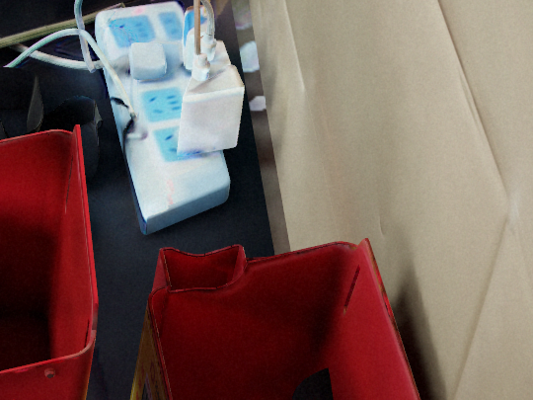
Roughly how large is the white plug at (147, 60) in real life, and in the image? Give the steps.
Actual span ≈ 2.8 cm
Opposite edges: (129, 62), (165, 59)
Span in pixels = √((165 − 129)² + (62 − 59)²) = 36 px
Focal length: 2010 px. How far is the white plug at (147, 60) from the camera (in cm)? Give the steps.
Depth = focal length × actual span / span in pixels = 2010 × 2.8 / 36 = 156.3 cm
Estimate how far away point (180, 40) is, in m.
1.57
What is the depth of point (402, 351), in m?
1.04
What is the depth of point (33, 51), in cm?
154.1
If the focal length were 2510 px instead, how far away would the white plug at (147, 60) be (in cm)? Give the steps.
Depth = focal length × actual span / span in pixels = 2510 × 2.8 / 36 = 195.2 cm
